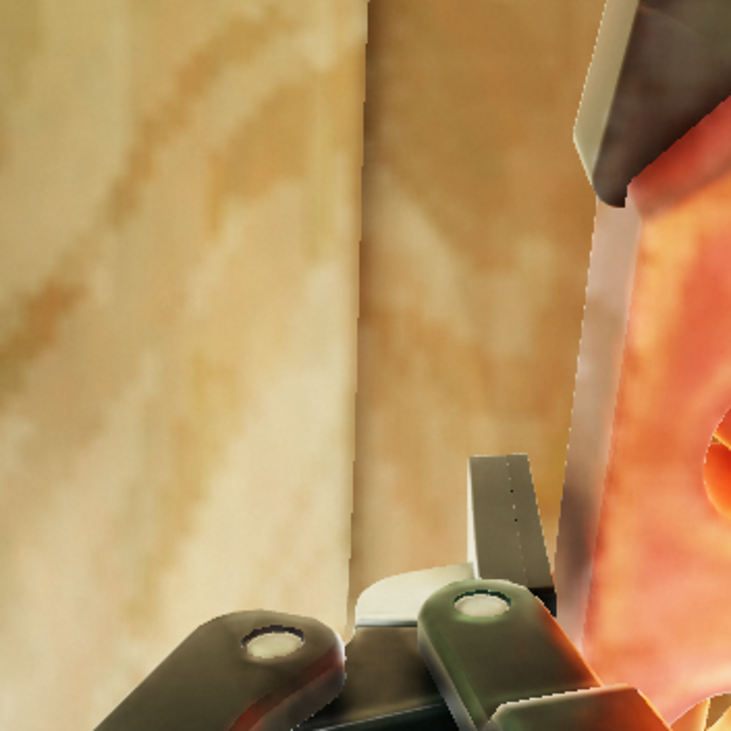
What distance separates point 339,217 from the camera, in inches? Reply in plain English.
In camera coordinates, point 339,217 has a depth of 8.8 in.
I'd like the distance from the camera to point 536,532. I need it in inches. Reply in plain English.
Point 536,532 is at a depth of 5.7 in.
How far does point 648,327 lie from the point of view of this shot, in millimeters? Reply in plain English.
Point 648,327 lies at roughly 134 mm from the camera.
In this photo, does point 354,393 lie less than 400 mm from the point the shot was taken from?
Yes.
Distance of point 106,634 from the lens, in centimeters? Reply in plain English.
The distance from the camera to point 106,634 is 15.9 cm.
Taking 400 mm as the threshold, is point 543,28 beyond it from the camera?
No.
